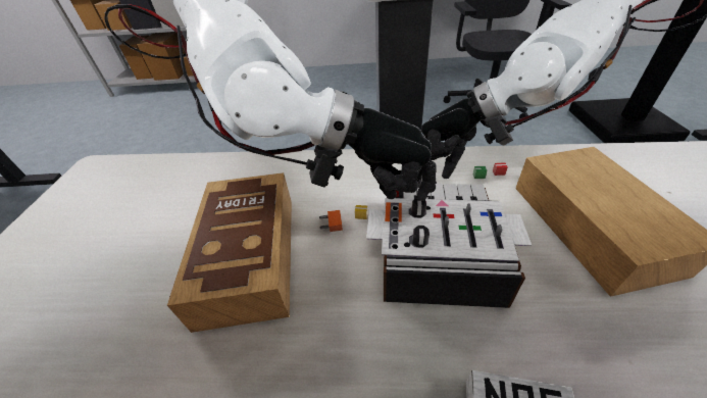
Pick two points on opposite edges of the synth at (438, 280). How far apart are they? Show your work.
Real size ≈ 19.1 cm
Edges: (383, 278), (521, 285)
Apparent size = √((521 - 383)² + (285 - 278)²) = 138 px
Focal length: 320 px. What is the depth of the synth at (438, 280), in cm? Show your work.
Depth = focal length · real size / apparent size = 320 · 19.1 / 138 = 44.3 cm
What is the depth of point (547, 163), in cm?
61.6
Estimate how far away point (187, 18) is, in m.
0.419
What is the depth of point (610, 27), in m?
0.504
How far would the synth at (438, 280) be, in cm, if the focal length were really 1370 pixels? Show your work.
Depth = focal length · real size / apparent size = 1370 · 19.1 / 138 = 189.6 cm
